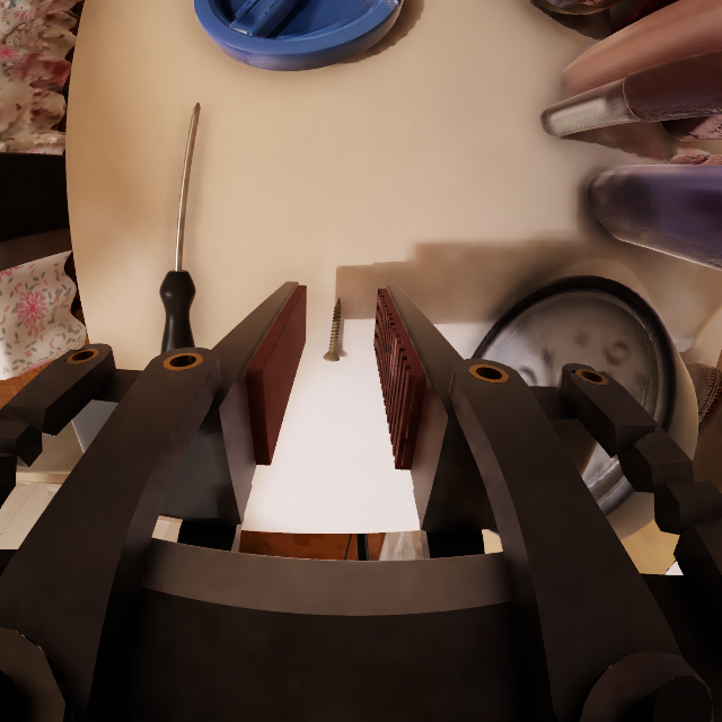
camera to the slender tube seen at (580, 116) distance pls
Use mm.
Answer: roughly 93 millimetres
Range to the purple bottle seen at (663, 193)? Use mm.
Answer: roughly 84 millimetres
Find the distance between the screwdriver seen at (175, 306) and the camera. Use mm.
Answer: roughly 132 millimetres
